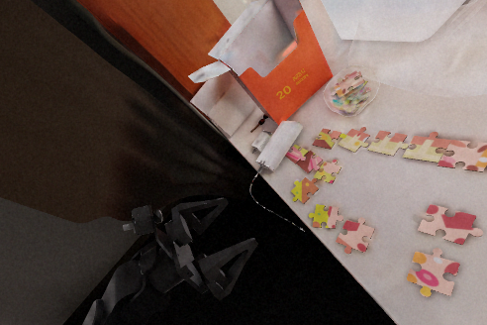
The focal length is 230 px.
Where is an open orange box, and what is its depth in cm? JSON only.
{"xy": [255, 45], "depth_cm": 64.3}
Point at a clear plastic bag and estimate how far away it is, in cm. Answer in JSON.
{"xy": [478, 50], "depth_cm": 36.2}
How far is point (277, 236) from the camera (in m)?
1.398
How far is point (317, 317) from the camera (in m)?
1.052
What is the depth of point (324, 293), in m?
1.078
